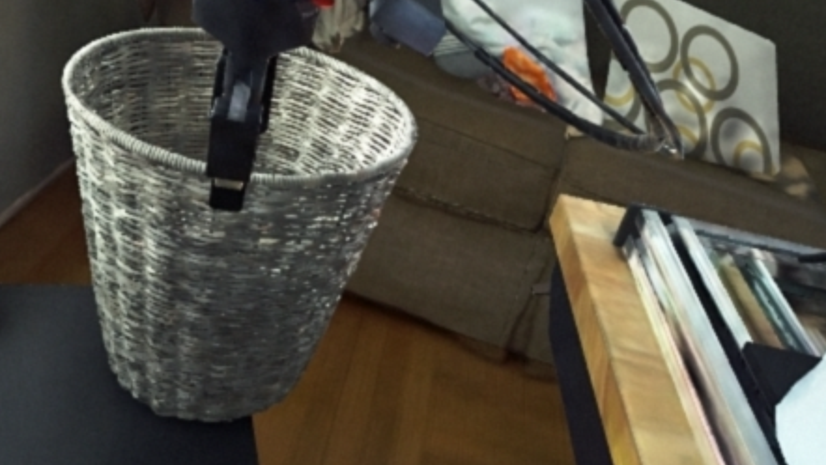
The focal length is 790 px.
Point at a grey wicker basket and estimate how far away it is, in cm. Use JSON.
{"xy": [174, 383], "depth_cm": 66.1}
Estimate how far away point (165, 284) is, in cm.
59.2
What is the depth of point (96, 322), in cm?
77.2
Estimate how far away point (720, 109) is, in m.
1.54
